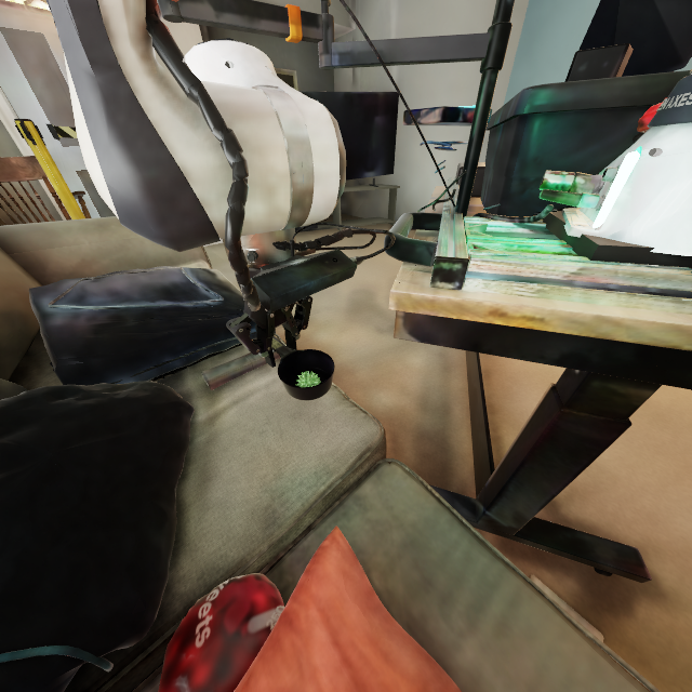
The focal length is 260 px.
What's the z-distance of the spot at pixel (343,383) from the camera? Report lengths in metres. 1.176 m
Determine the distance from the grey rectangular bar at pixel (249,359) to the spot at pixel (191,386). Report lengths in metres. 0.139 m
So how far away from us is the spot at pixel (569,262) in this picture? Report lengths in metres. 0.283 m
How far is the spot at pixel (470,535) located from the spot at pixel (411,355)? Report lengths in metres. 0.993 m
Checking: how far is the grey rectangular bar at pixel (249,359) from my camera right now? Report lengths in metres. 0.618 m
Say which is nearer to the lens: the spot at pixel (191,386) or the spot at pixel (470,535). The spot at pixel (470,535)
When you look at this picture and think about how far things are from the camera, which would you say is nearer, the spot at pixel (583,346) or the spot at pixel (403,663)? The spot at pixel (403,663)
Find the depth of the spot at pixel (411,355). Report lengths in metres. 1.323 m
